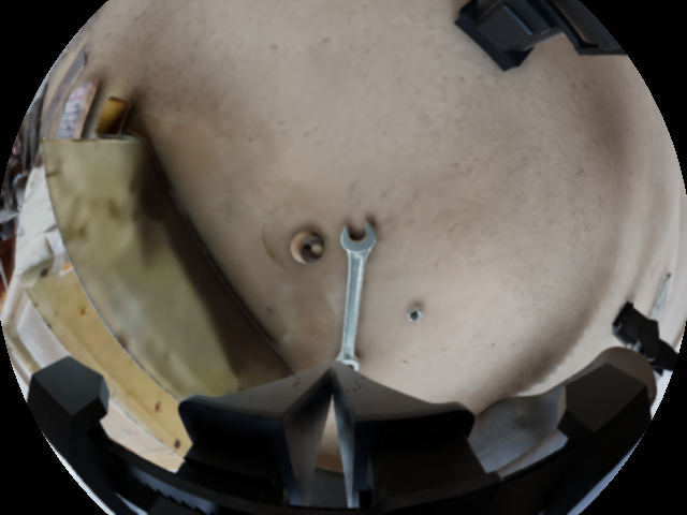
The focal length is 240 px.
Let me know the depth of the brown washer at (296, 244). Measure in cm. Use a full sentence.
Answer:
In camera coordinates, the brown washer at (296, 244) has a depth of 17.8 cm.
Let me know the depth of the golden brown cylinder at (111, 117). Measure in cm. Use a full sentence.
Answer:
In camera coordinates, the golden brown cylinder at (111, 117) has a depth of 11.2 cm.
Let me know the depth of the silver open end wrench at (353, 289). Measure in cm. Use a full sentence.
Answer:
In camera coordinates, the silver open end wrench at (353, 289) has a depth of 19.3 cm.
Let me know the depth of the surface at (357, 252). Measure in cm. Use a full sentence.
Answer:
In camera coordinates, the surface at (357, 252) has a depth of 18.0 cm.
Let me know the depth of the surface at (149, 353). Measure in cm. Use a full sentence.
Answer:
In camera coordinates, the surface at (149, 353) has a depth of 9.9 cm.
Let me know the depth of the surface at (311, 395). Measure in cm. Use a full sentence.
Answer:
In camera coordinates, the surface at (311, 395) has a depth of 6.5 cm.
